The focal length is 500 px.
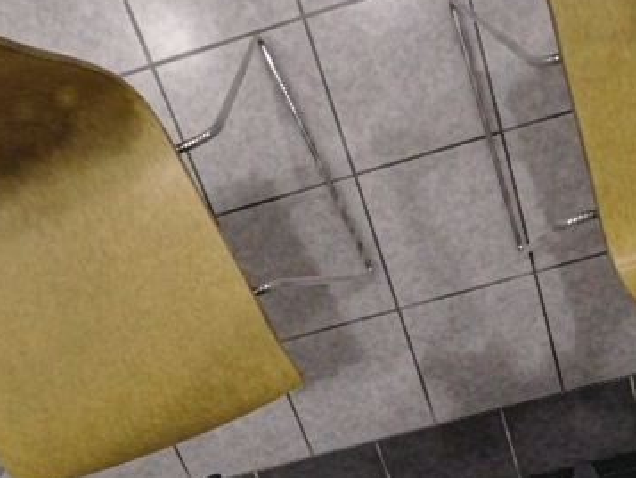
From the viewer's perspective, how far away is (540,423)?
106.3cm

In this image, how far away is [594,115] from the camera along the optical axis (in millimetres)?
482

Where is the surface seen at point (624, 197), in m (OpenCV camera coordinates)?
(0.345, -0.048, 0.508)

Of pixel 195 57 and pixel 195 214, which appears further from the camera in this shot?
pixel 195 57

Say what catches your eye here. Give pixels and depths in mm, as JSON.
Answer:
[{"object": "wooden chair", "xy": [25, 163], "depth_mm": 631}]

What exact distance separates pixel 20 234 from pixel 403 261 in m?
0.63

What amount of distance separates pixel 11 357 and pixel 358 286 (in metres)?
0.58

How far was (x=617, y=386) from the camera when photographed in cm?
100.6

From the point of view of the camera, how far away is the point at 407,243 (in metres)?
1.01

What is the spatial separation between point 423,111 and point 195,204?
1.708ft

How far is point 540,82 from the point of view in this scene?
884mm

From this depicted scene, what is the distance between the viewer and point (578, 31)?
45.6 cm

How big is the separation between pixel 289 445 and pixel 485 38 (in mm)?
976

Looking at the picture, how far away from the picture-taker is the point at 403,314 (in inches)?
41.63

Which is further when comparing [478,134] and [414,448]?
[414,448]

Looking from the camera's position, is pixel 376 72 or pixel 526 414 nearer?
pixel 376 72

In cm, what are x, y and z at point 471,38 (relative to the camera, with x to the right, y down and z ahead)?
(28.5, -37.1, 89.0)

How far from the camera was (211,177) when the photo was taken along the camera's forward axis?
1.06 meters
